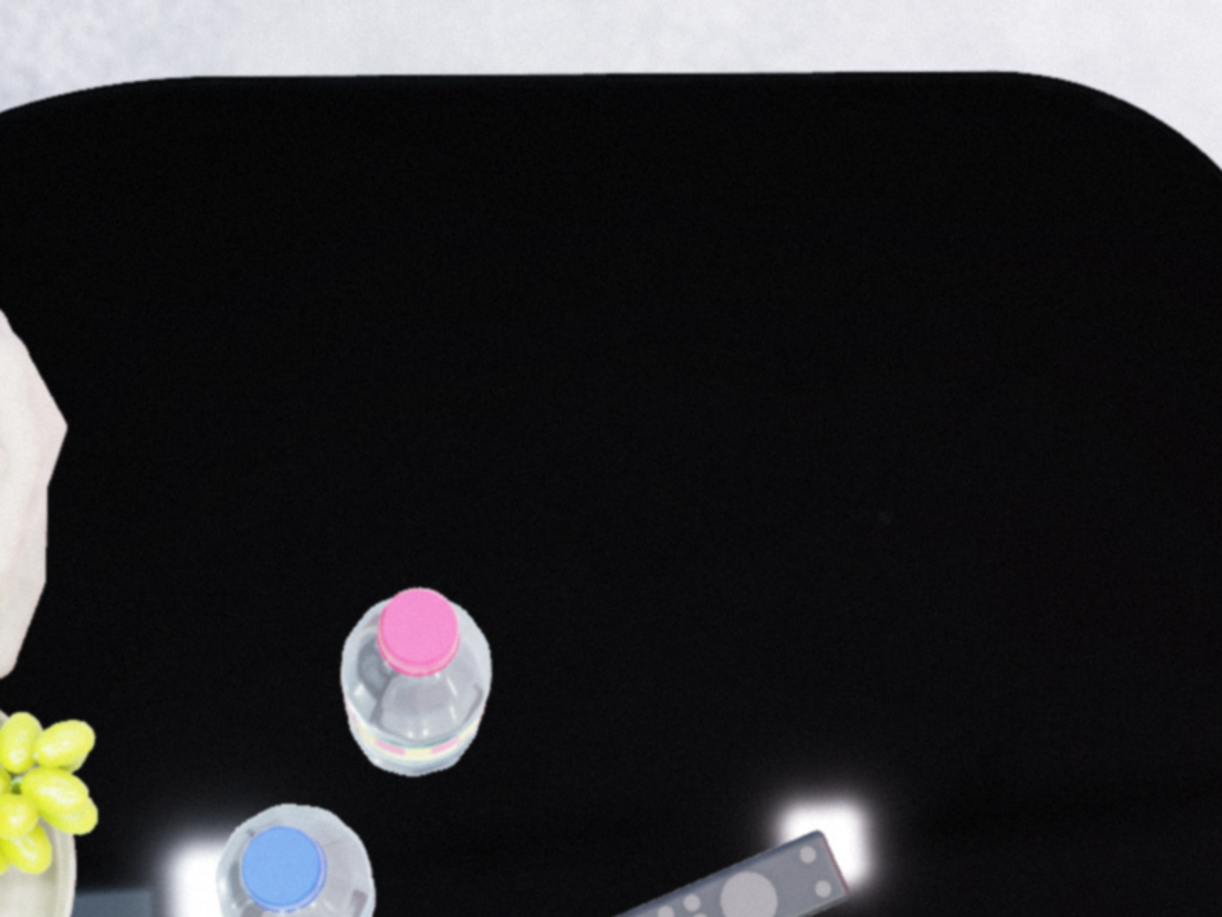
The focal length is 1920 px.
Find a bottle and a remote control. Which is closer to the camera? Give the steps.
Bottle: at (400, 726), depth: about 78.3 cm
Remote control: at (811, 874), depth: about 93.7 cm
Compare the depths: 78.3 < 93.7
Closer: bottle
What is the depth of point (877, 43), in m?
1.471
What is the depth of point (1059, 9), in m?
1.492
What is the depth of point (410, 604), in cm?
71.9
